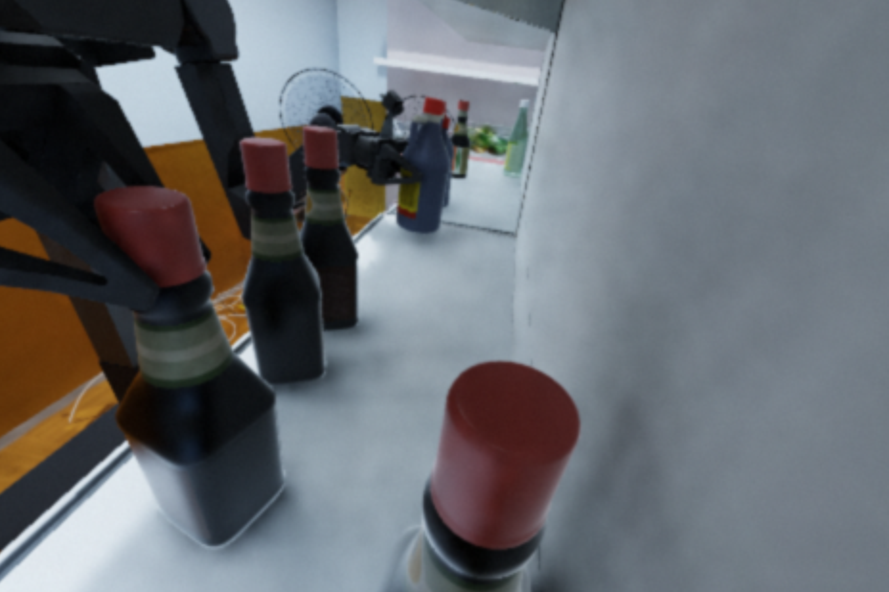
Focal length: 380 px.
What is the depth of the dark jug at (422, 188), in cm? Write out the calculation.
Physical size ~ 19.6 cm
Edge pixels: (417, 233), (432, 115)
Apparent size = sqrt((432 - 417)**2 + (233 - 115)**2) = 119 px
Depth = focal length * physical size / apparent size = 380 * 19.6 / 119 = 62.6 cm
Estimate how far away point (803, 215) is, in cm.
5.3
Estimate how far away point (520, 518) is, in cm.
8.1
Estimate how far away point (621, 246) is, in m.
0.13
